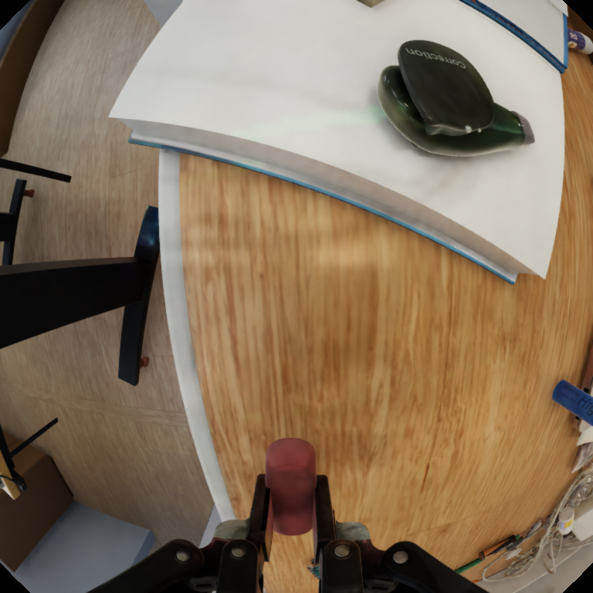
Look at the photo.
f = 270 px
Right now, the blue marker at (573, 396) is 20 cm from the gripper tips.
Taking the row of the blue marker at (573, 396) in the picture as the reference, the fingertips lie below it.
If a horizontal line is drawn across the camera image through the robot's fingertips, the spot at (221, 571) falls below it.
